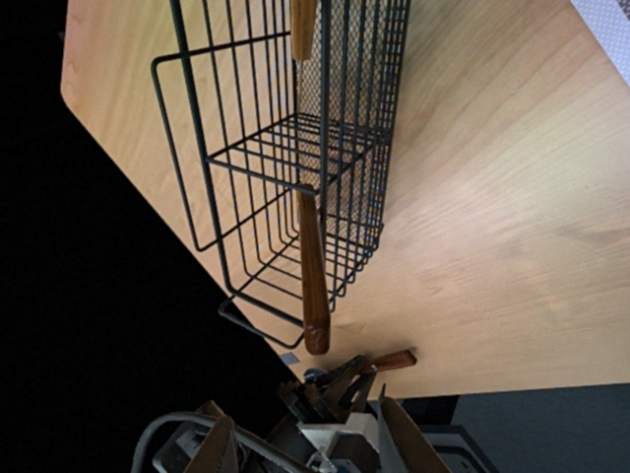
Find the depth of the utensil @ x=317, y=316. Report lengths in centimetres. Digits only. Answer: 11.7
In terms of distance from the camera, does the point at x=113, y=56 exceed the black wire basket @ x=178, y=15? Answer yes or no. Answer: yes
How far does the camera sit from the point at x=298, y=370? Report lengths in centimetres. Digits only. Answer: 55.1
What's nearer the camera in this picture, the point at x=477, y=412 or the point at x=39, y=456? Answer: point at x=39, y=456
